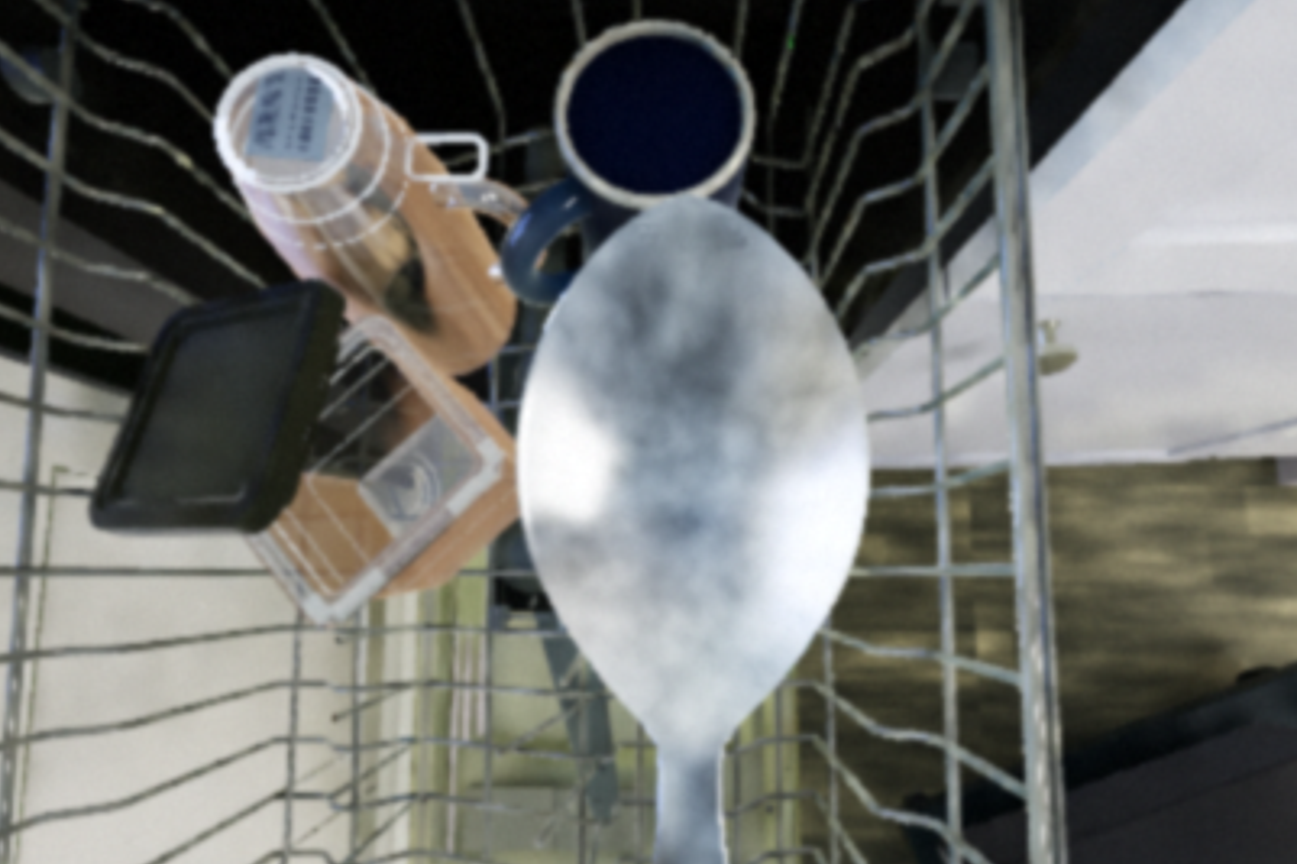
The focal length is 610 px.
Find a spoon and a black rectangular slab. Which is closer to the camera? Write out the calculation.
Spoon: at (745, 542), depth ≈ 8.0 cm
Black rectangular slab: at (253, 367), depth ≈ 23.3 cm
Comparison: 8.0 < 23.3
Closer: spoon
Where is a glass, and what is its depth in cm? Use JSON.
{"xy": [299, 144], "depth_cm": 20.2}
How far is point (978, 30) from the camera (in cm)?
29.2
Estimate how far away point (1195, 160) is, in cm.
22.4
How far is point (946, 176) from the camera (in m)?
0.33
